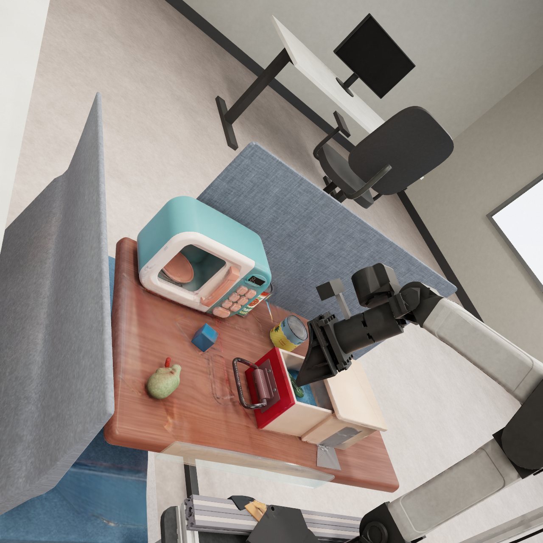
<question>Between the green toy seen at (169, 377) and the light wooden box seen at (348, 421), which is further from where the shot was taken?</question>
<answer>the light wooden box</answer>
<question>Is the drawer seen at (279, 413) less than 2000 mm away from where the picture was taken? Write 1 for yes and 0 for no.</question>
<answer>1</answer>
<question>Which is farther from the spot the photo was taken from, point (93, 529) or point (81, 123)?</question>
<answer>point (81, 123)</answer>
